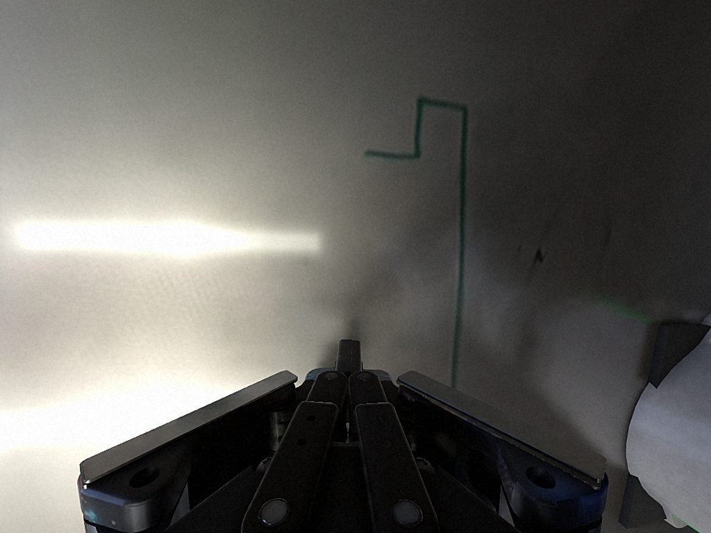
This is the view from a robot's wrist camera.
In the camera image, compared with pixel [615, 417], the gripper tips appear higher.
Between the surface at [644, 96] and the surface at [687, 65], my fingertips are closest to the surface at [644, 96].
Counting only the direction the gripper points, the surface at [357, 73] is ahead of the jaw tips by 1.1 centimeters.
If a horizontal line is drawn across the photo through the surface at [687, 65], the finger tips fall below it.
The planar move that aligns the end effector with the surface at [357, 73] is 0.4 centimeters to the right and 14.3 centimeters up.
